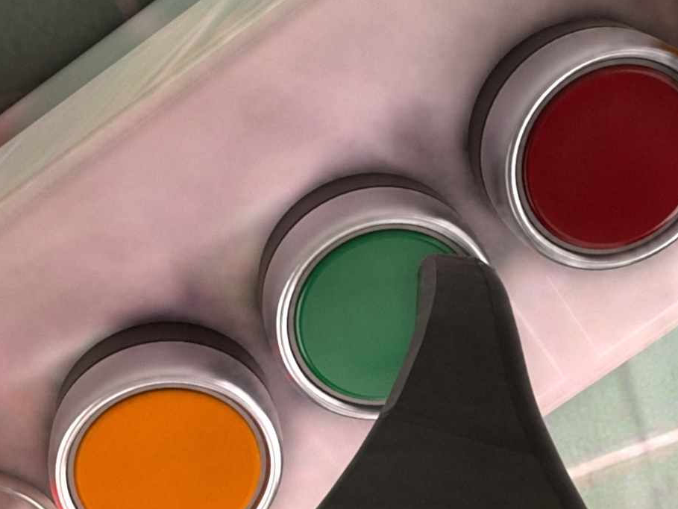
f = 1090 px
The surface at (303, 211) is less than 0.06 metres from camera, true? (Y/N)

N

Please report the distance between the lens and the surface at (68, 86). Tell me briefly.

From the lens, the surface at (68, 86) is about 0.157 metres away.

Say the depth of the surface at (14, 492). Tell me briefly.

From where the picture was taken, the surface at (14, 492) is about 0.133 metres away.

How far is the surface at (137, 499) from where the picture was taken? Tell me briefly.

The estimated depth of the surface at (137, 499) from the camera is 0.126 metres.

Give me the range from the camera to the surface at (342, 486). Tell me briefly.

Looking through the camera, the surface at (342, 486) is about 0.063 metres away.

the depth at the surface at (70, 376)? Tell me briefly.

From where the picture was taken, the surface at (70, 376) is about 0.129 metres away.

